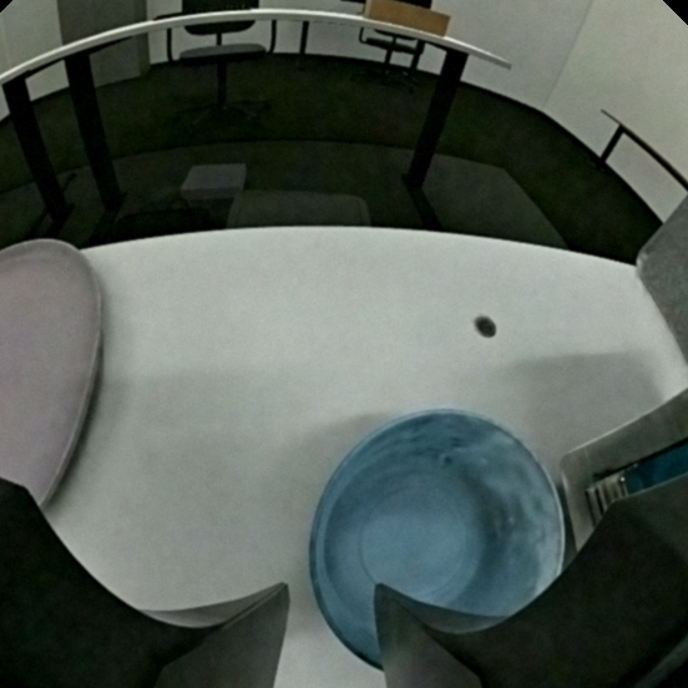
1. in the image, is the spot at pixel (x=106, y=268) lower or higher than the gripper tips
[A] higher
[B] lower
A
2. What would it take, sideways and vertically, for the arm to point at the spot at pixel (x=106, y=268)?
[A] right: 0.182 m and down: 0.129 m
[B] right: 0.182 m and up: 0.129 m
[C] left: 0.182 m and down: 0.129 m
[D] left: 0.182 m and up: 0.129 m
D
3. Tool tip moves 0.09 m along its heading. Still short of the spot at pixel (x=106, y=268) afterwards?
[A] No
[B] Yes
B
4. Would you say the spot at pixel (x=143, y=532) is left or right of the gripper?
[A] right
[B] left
B
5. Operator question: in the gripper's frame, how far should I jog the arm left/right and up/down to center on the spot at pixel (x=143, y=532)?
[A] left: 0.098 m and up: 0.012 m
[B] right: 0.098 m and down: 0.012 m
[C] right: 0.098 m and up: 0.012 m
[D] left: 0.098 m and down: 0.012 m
D
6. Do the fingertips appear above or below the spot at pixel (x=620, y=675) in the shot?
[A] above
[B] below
A
